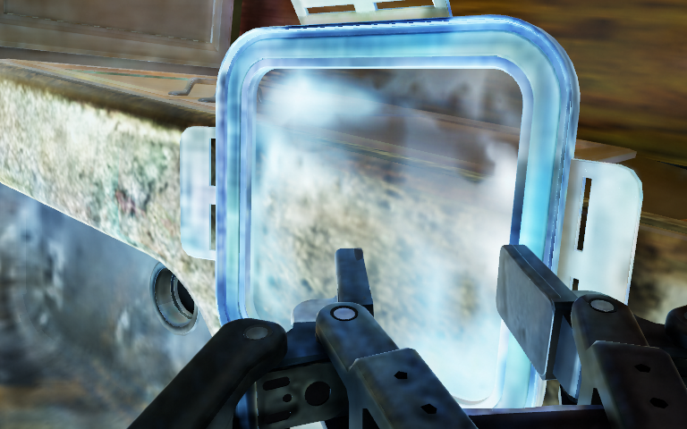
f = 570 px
Is the spot at (510, 21) less than 30 cm out from the lens?
Answer:
yes
Is the spot at (275, 348) less than 5 cm out from the lens?
Answer:
no
Is the spot at (197, 125) less than 10 cm out from the lens?
Answer:
no
Is the spot at (47, 298) less than 240 cm out from the lens?
Answer:
yes
Is the spot at (379, 351) less than 21 cm out from the lens?
Answer:
yes
Is the spot at (249, 59) less than 49 cm out from the lens?
Answer:
yes
how far away is the spot at (275, 348) from the spot at (47, 298)
Answer:
99.8 cm
